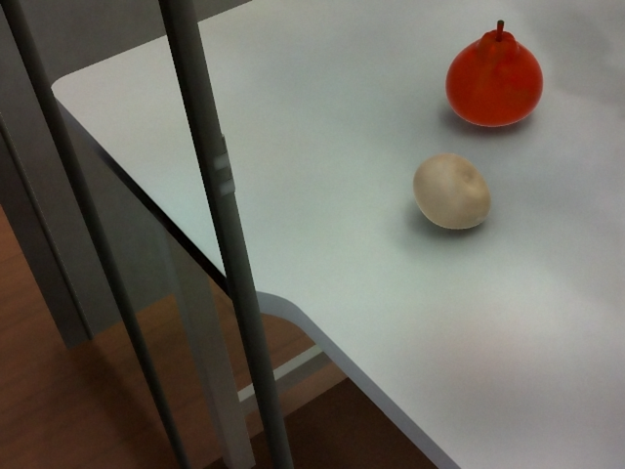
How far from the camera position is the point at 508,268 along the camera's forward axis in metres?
0.624

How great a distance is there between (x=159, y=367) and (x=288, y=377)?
1.122ft

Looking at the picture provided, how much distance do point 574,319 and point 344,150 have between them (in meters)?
0.269

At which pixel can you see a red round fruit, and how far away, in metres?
(499, 97), 0.716 metres

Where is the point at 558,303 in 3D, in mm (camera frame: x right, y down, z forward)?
(175, 49, 594)

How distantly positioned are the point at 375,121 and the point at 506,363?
1.005 ft

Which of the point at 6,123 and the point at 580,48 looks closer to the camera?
the point at 580,48

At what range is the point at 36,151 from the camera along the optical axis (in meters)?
1.357

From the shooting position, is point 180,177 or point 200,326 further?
point 200,326

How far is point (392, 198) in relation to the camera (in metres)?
0.698

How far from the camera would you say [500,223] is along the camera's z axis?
66.2 cm

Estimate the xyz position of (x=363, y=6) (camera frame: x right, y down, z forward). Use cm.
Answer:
(5.9, -26.4, 96.0)

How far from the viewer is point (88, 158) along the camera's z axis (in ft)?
4.663

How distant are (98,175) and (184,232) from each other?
810mm

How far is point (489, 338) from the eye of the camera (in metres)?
0.576

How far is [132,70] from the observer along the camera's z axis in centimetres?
90.1

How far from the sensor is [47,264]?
1.480 meters
